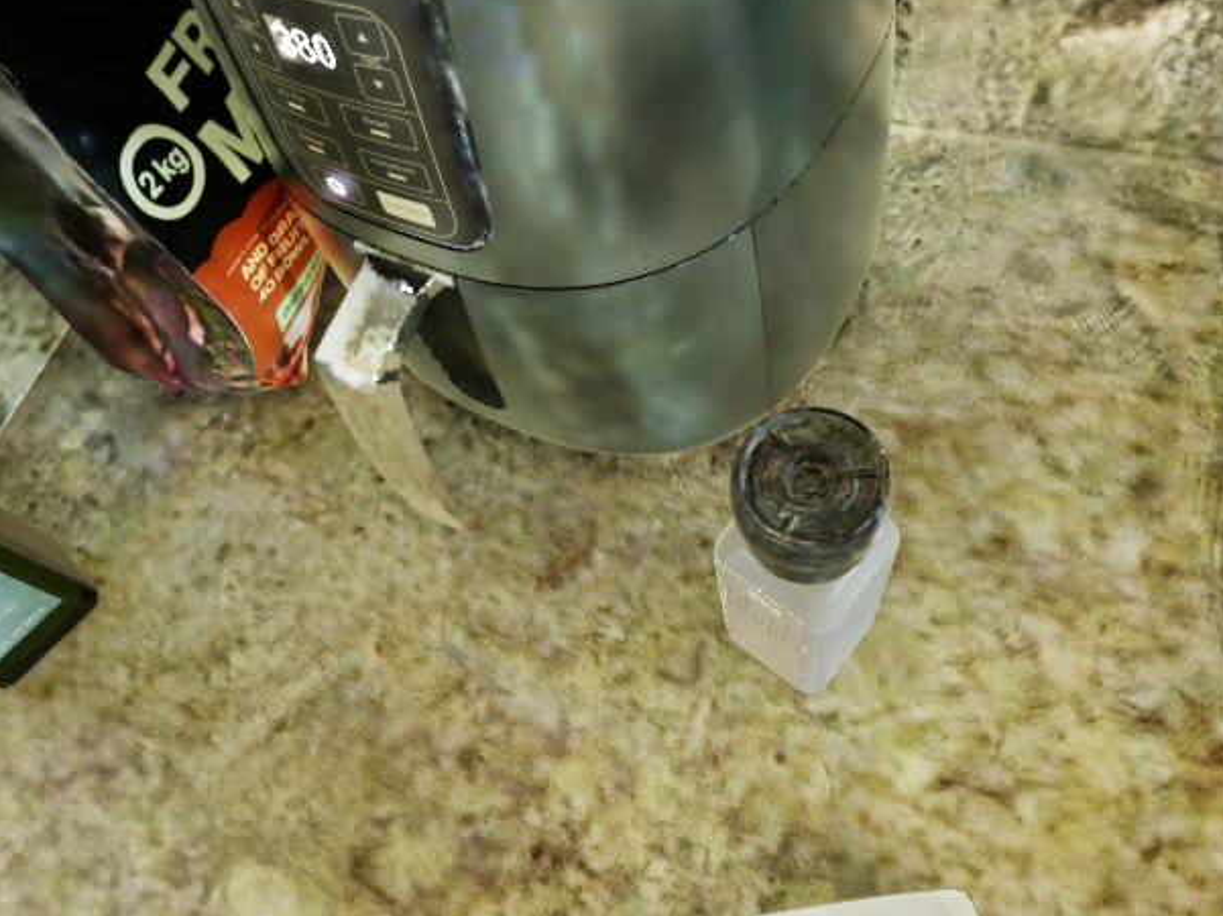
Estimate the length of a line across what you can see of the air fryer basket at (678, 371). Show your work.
Real span ≈ 20.4 cm
Edges: (319, 344), (768, 396)
Span in pixels = √((768 − 319)² + (396 − 344)²) = 452 px
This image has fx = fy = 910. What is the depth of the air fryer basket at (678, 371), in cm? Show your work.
Distance from the camera = focal length × real span / span in pixels = 910 × 20.4 / 452 = 41.1 cm
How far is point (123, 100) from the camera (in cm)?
40.7
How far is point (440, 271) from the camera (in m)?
0.350
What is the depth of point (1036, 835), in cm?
38.9
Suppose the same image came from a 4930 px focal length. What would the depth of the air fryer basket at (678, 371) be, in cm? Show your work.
Distance from the camera = focal length × real span / span in pixels = 4930 × 20.4 / 452 = 222.5 cm
